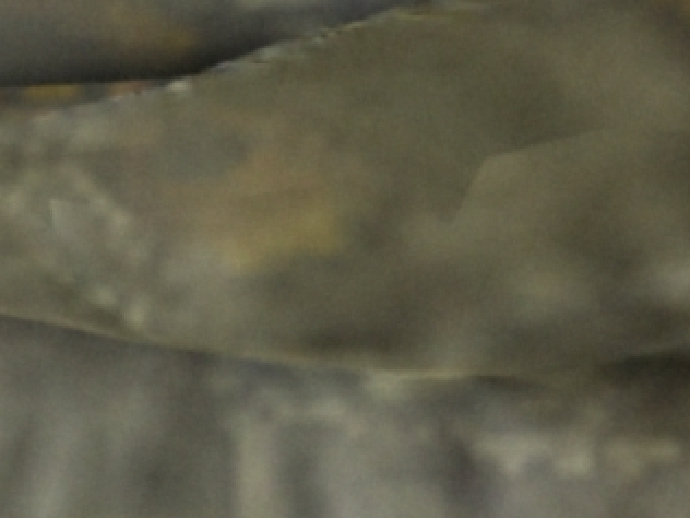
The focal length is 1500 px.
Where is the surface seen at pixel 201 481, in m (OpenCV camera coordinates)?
(-0.006, 0.009, 0.060)

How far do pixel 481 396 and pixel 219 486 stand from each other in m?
0.013

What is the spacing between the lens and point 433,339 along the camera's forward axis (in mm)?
43

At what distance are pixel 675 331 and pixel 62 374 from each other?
29mm

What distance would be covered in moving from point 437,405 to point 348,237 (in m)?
0.015

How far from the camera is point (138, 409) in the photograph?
0.200 feet

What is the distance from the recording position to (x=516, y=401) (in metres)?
0.052

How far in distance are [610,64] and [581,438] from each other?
0.020 metres

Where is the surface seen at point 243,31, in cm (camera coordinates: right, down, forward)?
(-0.3, -0.8, 5.0)

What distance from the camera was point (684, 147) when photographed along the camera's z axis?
3.5 centimetres

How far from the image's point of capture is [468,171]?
38 millimetres

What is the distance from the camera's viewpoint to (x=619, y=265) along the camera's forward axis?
0.039m

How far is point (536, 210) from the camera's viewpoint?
3.8 centimetres

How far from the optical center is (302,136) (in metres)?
0.039

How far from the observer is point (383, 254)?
0.041 meters

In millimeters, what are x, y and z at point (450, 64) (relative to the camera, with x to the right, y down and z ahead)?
(3, -5, 36)
